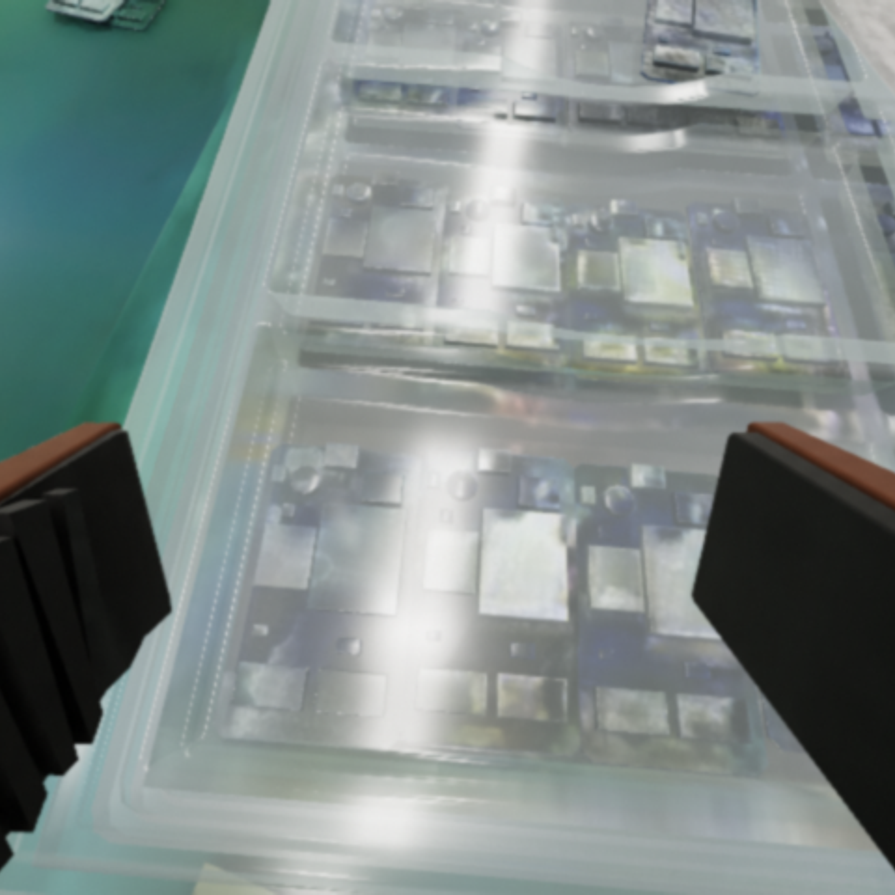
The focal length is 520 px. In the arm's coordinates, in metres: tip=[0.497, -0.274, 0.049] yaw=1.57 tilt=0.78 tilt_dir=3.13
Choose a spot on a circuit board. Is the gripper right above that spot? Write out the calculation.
Circuit board: at (125, 17)
Spot straight below the gripper: (430, 563)
Error right in the image ≈ -0.158 m
Error up in the image ≈ 0.298 m
Image right, in the arm's axes = (cos(yaw), sin(yaw)) = (cos(1.57), sin(1.57)) = (0.001, 1.000)
Image up, in the arm's axes = (-sin(yaw), cos(yaw)) = (-1.000, 0.001)
Move = error right · image right + error up · image up = -0.158 · (0.001, 1.000) + 0.298 · (-1.000, 0.001) = (-0.298, -0.158) m
Goal = tip + move = (0.497, -0.274) + (-0.298, -0.158) = (0.199, -0.432) m
Distance to move = √((-0.298)² + (-0.158)²) = 0.337 m
Lined up (within 0.02 m)? 0.337 ≥ 0.02, so no
